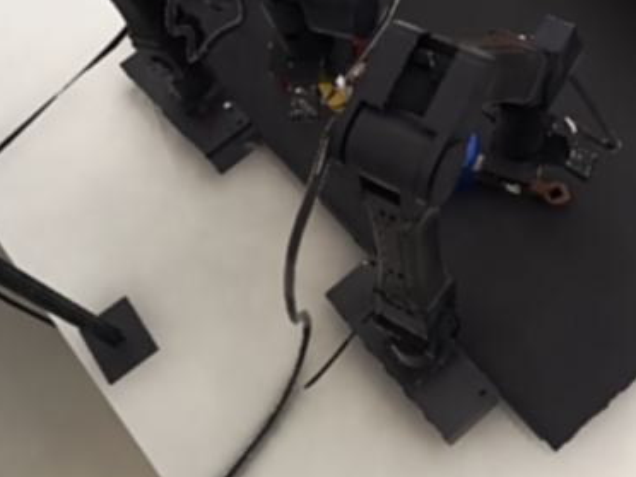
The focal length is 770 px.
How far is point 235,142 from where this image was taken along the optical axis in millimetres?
1154

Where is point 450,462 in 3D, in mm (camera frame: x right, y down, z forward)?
(164, 275, 926)

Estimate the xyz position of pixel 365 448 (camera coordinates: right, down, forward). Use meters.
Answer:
(0.061, 0.265, 0.961)

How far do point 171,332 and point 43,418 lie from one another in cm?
95.4

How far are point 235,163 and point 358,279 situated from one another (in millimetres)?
294

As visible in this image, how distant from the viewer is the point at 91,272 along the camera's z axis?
3.835ft

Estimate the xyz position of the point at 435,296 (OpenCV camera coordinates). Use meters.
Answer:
(0.121, 0.060, 0.779)

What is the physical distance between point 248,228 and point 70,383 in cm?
98.4

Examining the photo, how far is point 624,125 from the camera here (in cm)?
102.6

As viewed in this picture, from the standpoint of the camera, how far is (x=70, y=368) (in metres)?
1.924

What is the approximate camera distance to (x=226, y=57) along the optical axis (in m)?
1.248

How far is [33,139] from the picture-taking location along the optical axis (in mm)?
1301

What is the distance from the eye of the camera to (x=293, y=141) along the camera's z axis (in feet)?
3.779

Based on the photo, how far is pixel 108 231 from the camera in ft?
3.908

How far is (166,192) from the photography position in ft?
3.918
